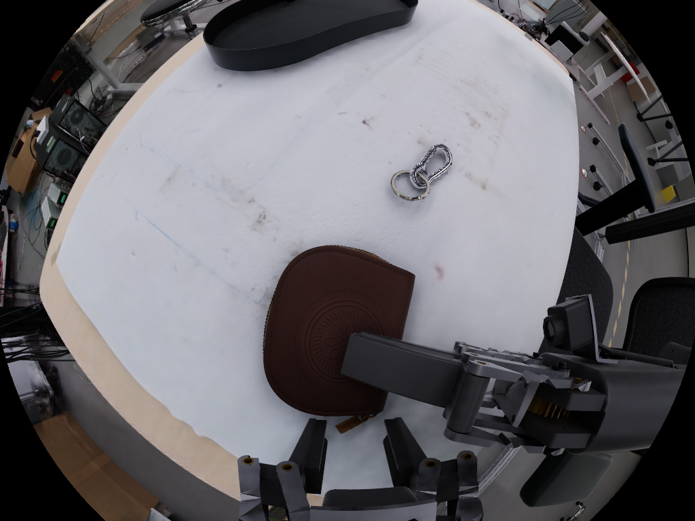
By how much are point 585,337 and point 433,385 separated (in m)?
0.084

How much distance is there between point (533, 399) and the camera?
75mm

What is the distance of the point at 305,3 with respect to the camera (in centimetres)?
19.8

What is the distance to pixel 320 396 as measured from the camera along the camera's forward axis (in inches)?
5.29

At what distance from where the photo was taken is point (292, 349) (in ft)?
0.446

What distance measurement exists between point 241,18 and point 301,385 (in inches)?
16.24

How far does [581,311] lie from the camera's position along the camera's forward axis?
0.080 meters

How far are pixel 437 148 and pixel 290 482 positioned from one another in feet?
0.778

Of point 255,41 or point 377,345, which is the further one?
point 255,41

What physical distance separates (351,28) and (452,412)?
0.324 m

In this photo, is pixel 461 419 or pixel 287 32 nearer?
pixel 461 419

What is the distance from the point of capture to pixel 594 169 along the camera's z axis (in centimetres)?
91.9

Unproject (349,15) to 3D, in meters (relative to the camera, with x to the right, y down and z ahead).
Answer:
(0.003, -0.311, 0.201)

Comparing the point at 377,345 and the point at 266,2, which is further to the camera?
the point at 266,2

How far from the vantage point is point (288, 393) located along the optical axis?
13.3 centimetres

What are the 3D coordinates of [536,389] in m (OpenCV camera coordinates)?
(0.080, 0.054, 0.072)

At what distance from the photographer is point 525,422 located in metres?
0.070

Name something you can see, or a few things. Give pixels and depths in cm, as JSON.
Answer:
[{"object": "brown leather wallet", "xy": [309, 319], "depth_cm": 13.9}, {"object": "silver keychain", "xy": [393, 188], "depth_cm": 17.2}]
